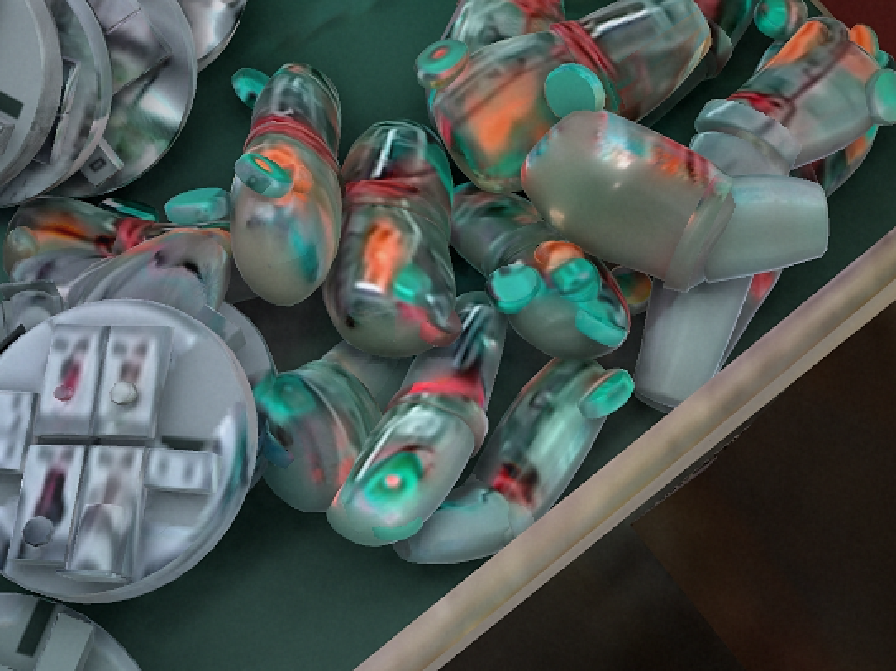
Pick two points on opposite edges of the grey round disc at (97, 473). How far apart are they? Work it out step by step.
Physical span ≈ 11.4 cm
Edges: (56, 598), (155, 302)
Span in the image = sqrt((155 - 56)^2 + (598 - 302)^2) = 312 px
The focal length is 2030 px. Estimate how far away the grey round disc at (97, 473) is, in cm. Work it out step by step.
Depth = focal length * physical span / span in the image = 2030 * 11.4 / 312 = 74.2 cm
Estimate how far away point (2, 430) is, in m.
0.75
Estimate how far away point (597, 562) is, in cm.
166.2
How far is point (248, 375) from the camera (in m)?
0.78
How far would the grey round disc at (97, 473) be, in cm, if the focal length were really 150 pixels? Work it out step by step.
Depth = focal length * physical span / span in the image = 150 * 11.4 / 312 = 5.5 cm
